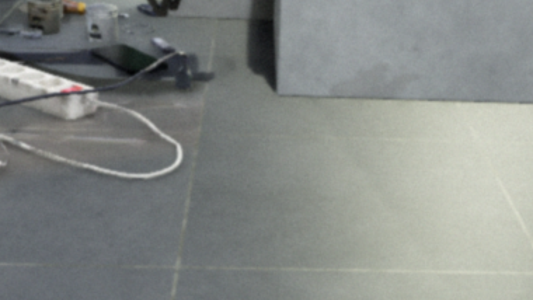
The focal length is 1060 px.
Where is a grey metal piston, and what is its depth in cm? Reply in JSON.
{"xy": [101, 14], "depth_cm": 189.6}
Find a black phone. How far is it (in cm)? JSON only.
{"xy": [126, 59], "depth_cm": 179.3}
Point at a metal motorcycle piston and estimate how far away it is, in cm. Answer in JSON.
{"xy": [42, 10], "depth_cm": 192.8}
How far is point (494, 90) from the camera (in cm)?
171.1
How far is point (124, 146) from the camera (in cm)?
145.0
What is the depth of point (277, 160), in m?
1.43
